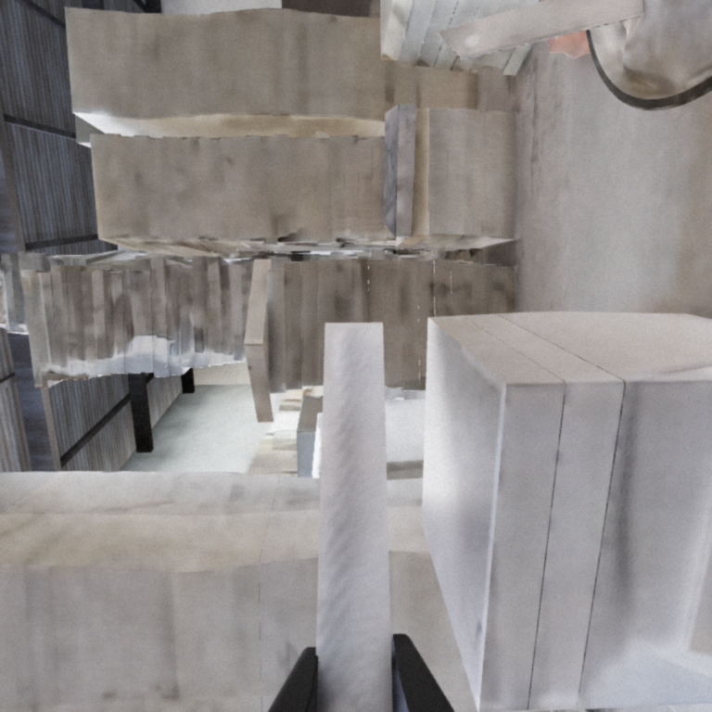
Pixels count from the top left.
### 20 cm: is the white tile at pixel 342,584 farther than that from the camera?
No.

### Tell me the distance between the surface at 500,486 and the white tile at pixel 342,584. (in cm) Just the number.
5

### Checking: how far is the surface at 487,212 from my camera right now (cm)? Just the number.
45

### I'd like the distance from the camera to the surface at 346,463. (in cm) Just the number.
12

